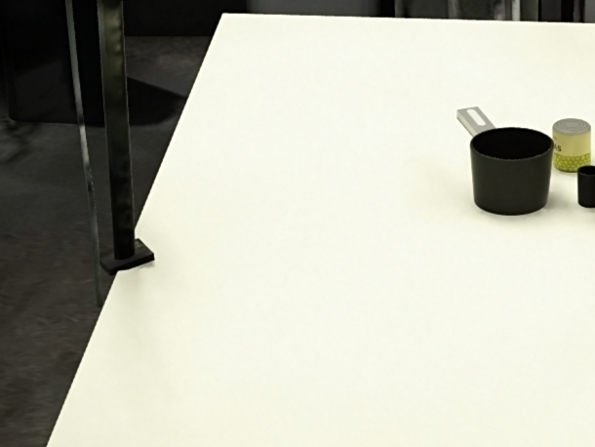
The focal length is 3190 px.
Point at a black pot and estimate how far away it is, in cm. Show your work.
Position in the image: (526, 153)
Opposite edges: (471, 166), (553, 148)
Apparent size = √((553 − 471)² + (166 − 148)²) = 84 px
Physical size ≈ 9.2 cm
Distance = focal length × physical size ÷ apparent size = 3190 × 9.2 ÷ 84 = 349.4 cm
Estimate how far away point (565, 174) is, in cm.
359.3
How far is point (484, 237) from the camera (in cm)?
343.3
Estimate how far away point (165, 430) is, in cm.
302.3
